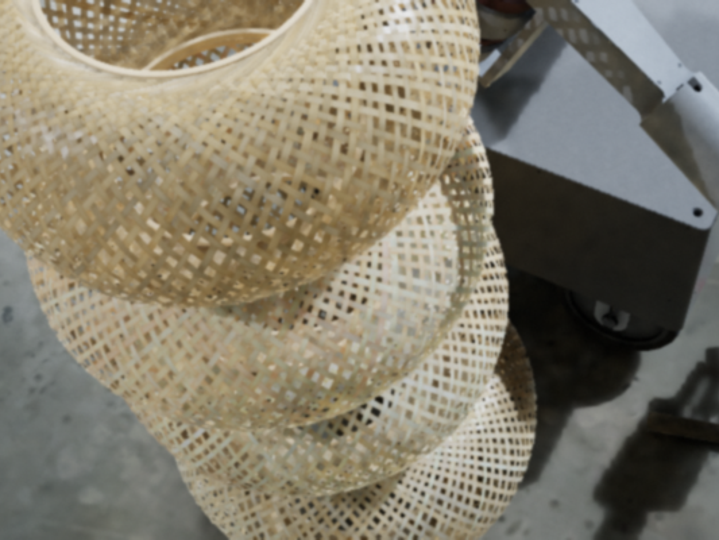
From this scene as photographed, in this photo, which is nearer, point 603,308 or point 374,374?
point 374,374

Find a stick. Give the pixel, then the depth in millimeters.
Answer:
(715, 434), 1865 millimeters

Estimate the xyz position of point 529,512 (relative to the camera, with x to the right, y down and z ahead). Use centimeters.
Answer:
(20.7, 29.5, 183.0)

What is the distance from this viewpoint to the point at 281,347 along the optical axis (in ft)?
4.071

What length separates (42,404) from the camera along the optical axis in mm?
1932

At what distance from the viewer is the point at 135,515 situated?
1.837m

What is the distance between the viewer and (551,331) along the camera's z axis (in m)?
1.984

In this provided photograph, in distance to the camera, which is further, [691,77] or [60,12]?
[60,12]

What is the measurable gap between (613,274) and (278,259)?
0.712m

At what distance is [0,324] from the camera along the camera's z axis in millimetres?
2006

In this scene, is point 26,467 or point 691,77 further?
point 26,467

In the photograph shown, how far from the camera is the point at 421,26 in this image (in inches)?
43.32

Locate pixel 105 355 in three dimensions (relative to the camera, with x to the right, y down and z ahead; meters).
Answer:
(-0.217, 0.073, 1.288)

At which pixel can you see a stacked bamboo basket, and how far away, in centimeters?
(362, 350), 126.2 centimeters

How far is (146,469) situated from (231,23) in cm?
70.6

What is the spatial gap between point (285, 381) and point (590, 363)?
2.580ft

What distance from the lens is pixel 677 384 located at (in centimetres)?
193.3

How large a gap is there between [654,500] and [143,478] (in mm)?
630

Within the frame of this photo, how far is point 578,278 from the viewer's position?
1753 millimetres
